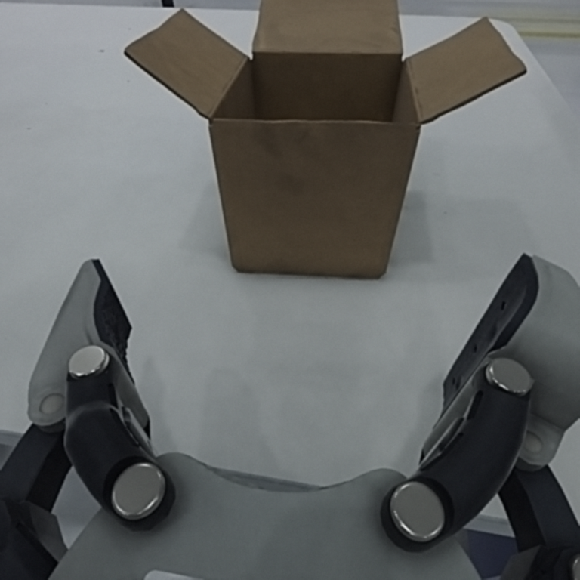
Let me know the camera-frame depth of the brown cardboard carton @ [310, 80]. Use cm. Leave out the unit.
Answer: 20.1
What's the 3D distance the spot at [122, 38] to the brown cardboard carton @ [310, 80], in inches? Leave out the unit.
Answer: 15.4
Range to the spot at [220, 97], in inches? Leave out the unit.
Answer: 6.2
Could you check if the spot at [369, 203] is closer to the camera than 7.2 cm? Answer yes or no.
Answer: No.
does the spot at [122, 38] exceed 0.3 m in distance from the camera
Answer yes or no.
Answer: Yes.
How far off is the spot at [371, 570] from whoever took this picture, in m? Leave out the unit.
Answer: 0.058
